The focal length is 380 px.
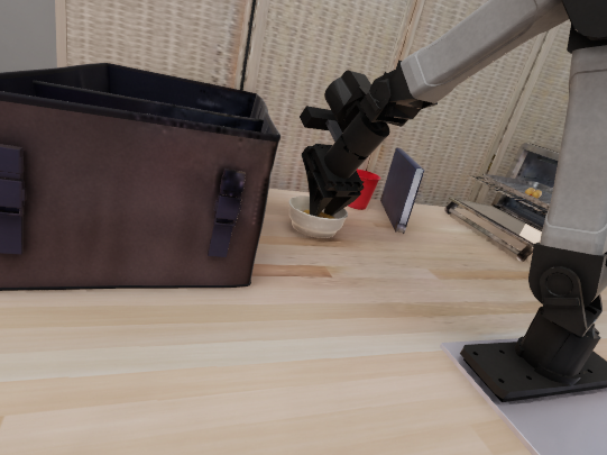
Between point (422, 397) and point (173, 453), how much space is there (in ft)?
0.78

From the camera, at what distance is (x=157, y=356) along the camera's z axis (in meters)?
0.36

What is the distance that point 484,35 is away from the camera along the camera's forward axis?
0.43 metres

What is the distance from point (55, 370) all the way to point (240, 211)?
0.744ft

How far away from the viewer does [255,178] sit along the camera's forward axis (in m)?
0.43

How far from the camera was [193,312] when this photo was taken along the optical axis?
0.43 m

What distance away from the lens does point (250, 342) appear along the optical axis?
40.5 centimetres

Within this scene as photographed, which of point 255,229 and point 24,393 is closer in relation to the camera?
point 24,393

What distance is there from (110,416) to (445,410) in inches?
11.80

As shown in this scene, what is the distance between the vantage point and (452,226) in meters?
0.93

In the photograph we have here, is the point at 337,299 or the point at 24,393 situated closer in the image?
the point at 24,393

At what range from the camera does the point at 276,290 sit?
0.51 metres

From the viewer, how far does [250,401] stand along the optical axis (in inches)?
13.17

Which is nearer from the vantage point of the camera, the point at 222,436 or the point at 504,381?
the point at 222,436

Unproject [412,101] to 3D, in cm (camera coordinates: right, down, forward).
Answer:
(14.6, -16.8, 50.9)

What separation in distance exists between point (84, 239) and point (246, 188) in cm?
17.5

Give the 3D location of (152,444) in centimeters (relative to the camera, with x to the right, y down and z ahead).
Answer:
(-11.1, 15.9, 28.3)
